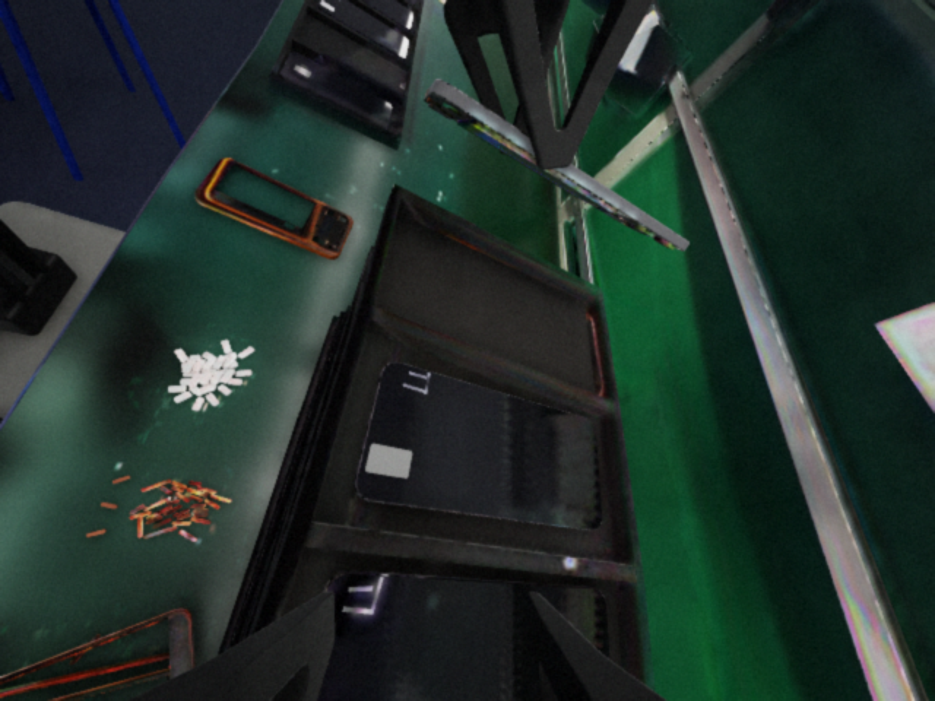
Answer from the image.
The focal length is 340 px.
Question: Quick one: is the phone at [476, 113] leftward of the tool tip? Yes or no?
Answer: No

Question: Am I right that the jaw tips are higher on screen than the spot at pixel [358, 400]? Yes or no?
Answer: No

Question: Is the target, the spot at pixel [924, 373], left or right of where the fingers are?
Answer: Right

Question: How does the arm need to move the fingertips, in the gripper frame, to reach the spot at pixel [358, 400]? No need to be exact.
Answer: Left by 0.05 m, up by 0.04 m, forward by 0.09 m

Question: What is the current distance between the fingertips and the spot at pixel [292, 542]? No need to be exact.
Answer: 0.08 m

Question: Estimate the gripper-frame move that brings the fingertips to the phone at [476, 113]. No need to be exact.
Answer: Right by 0.01 m, up by 0.17 m, forward by 0.06 m

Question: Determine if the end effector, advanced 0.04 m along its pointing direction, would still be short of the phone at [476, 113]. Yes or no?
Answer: Yes

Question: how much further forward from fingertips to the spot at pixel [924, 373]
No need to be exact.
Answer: 0.12 m

